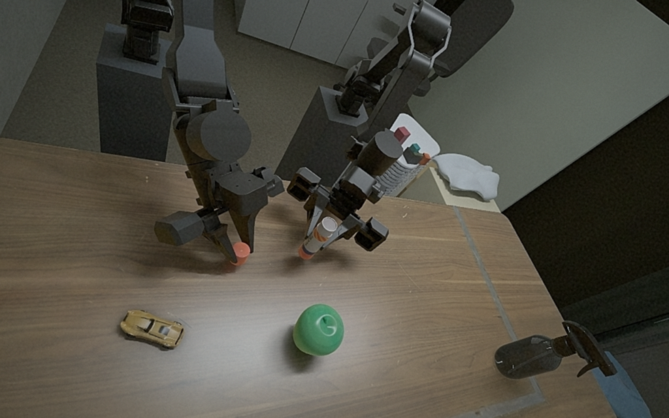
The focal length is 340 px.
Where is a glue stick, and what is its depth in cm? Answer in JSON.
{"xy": [319, 238], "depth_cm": 51.8}
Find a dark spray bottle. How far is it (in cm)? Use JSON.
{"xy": [521, 364], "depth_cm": 61.7}
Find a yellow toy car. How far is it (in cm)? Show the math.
Position in the image: (164, 330)
Opposite edges: (123, 319), (182, 338)
Size in pixels = sqrt((182 - 123)^2 + (338 - 319)^2) = 62 px
Actual size: about 7.4 cm
Depth = focal length * actual size / size in pixels = 340 * 7.4 / 62 = 40.6 cm
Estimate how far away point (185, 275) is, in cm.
49.5
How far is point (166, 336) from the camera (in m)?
0.431
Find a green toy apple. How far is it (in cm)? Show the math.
Position in the image: (313, 340)
Opposite edges: (308, 353), (331, 307)
Size in pixels = sqrt((331 - 308)^2 + (353 - 307)^2) = 51 px
Actual size: about 7.0 cm
Depth = focal length * actual size / size in pixels = 340 * 7.0 / 51 = 46.7 cm
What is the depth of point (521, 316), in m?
0.786
